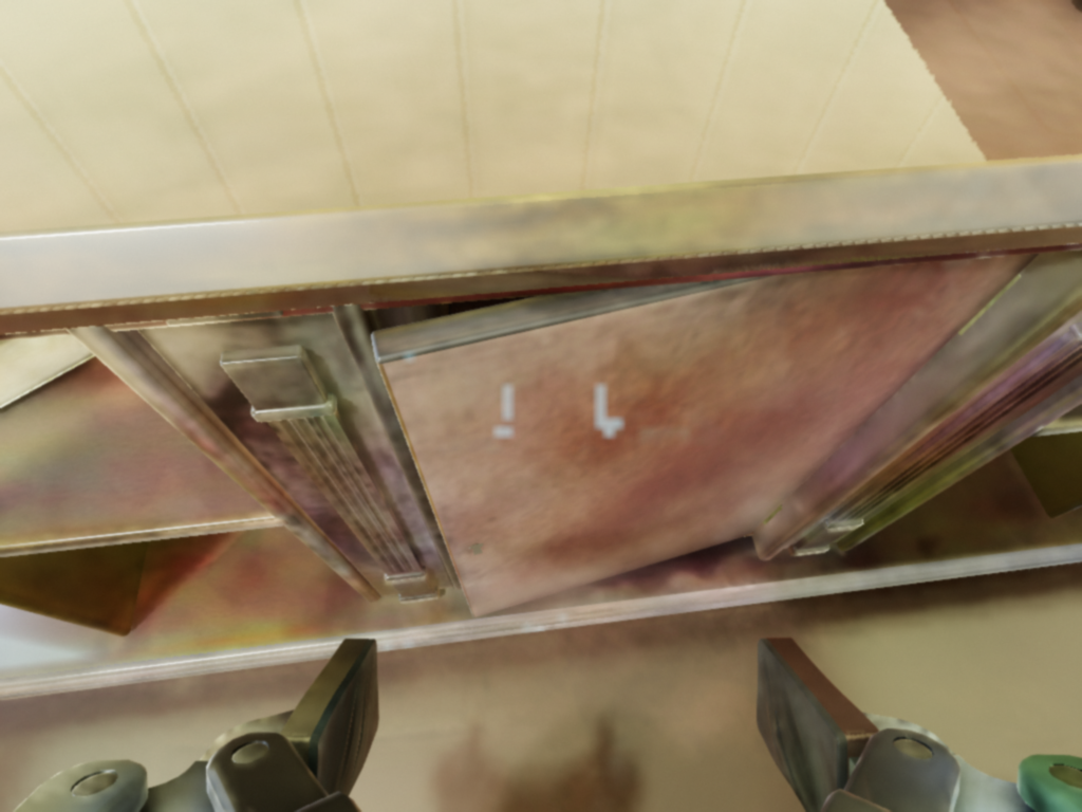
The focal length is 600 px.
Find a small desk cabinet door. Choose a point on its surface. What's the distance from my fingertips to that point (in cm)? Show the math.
Where the fingertips would meet: pixel (566, 653), depth: about 14.9 cm
Small desk cabinet door: pixel (525, 426), depth: about 13.8 cm
Ahead = object depth - fingertip depth = 13.8 - 14.9 = -1.1 cm
Right of the fingertips: about -1.0 cm
Down from the fingertips: about -5.6 cm
Distance = sqrt(ahead^2 + right^2 + down^2) = sqrt((-1.1)^2 + (-1.0)^2 + (-5.6)^2) = 5.8 cm
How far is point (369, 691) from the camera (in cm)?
12.8
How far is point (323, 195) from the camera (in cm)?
8.4
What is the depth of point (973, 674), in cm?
29.2
